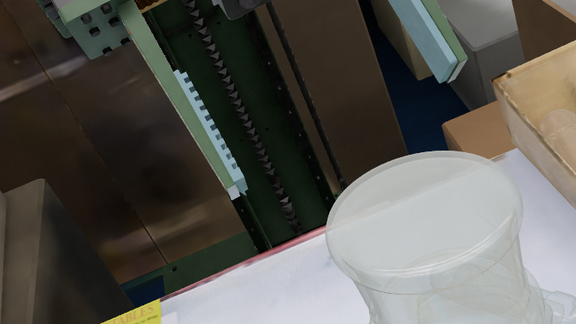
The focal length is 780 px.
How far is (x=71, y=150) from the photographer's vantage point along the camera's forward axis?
158.2 centimetres

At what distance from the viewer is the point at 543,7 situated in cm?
83.8

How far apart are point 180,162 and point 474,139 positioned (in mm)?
603

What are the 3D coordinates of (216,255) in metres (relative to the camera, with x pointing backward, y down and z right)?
(-1.349, 0.161, -0.123)

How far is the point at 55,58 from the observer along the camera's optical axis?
1.474 metres

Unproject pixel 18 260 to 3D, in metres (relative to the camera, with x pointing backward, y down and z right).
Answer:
(-0.992, 0.124, -0.340)

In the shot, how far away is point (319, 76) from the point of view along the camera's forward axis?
5.253 feet

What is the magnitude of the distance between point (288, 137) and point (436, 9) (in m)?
0.844

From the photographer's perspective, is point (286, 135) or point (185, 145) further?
point (185, 145)

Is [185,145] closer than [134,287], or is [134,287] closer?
[185,145]

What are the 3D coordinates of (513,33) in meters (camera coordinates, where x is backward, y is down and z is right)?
(-1.570, -0.256, 0.451)

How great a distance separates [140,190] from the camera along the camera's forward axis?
5.451ft

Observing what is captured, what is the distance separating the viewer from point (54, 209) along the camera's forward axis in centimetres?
112.3

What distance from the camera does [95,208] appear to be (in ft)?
5.467

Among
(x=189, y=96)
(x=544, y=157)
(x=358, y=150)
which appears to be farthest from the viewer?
(x=358, y=150)

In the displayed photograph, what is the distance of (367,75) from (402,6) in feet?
4.364

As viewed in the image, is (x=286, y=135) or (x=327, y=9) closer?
(x=286, y=135)

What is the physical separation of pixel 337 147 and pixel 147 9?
54.85 inches

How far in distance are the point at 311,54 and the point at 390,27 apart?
1.920 ft

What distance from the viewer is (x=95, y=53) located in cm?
31.3

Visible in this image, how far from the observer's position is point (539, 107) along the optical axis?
505mm

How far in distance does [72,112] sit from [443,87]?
0.911m

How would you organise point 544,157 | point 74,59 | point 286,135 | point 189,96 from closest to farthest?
point 189,96 → point 544,157 → point 286,135 → point 74,59
